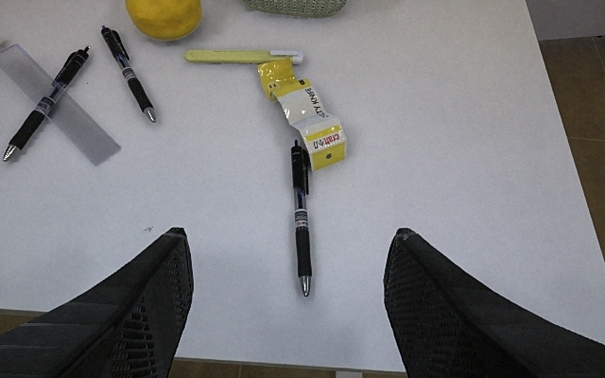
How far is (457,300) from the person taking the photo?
78 millimetres

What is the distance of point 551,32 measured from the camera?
1542 millimetres

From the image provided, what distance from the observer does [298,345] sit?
0.311 meters

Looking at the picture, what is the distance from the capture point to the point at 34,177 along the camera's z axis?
366 mm

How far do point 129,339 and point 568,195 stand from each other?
420mm

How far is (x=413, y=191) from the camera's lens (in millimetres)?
380

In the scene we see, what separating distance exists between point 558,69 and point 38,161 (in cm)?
168.9

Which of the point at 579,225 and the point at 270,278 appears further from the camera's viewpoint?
the point at 579,225

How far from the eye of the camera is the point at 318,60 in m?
0.452

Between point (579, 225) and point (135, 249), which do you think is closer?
point (135, 249)

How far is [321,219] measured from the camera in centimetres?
36.1

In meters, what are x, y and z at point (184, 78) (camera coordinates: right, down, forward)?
(-0.122, -0.114, 0.429)

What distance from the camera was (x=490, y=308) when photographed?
0.075 m

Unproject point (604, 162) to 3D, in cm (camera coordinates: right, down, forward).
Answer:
(96.7, -8.6, 133.0)

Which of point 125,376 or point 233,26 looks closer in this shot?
point 125,376

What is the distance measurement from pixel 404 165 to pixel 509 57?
0.204 m

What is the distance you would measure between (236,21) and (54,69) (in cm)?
19.8
